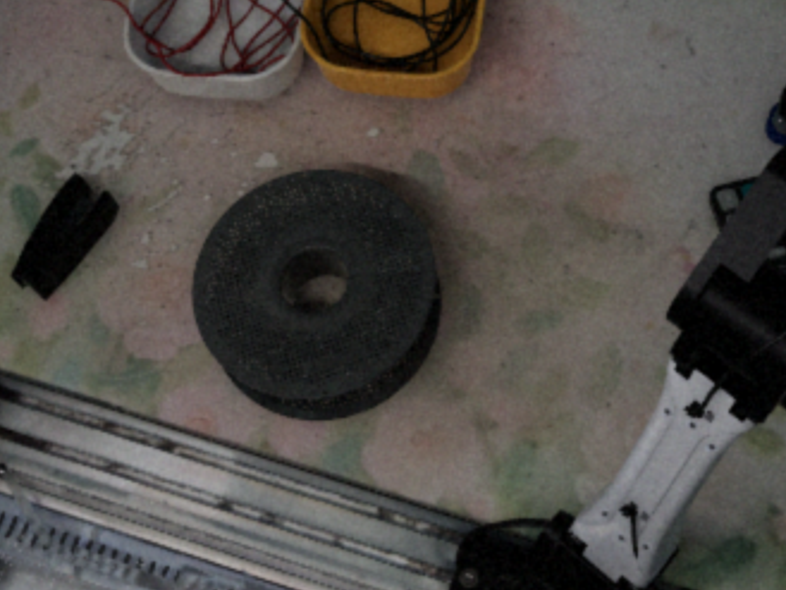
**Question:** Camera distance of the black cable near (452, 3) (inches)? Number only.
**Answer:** 47.7

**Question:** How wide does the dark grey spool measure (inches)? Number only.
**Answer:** 7.9

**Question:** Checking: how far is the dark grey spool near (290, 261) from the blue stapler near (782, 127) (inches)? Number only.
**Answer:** 17.9

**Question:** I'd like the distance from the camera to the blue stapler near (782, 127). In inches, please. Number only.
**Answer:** 46.8

